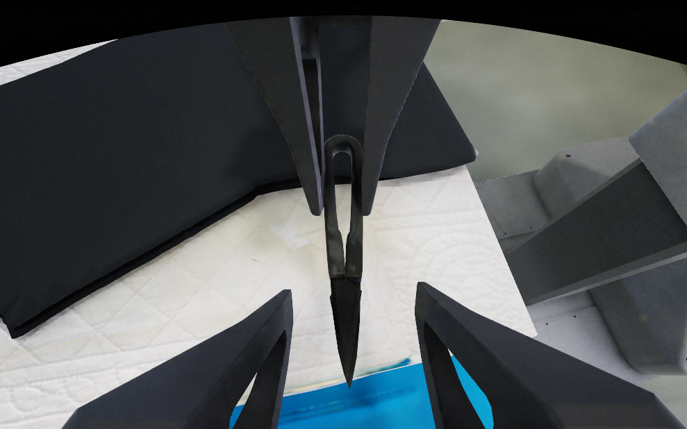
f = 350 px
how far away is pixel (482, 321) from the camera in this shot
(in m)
0.082
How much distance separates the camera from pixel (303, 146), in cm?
11.6
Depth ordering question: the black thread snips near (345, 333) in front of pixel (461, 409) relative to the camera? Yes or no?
No
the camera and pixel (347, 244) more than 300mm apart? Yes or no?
No
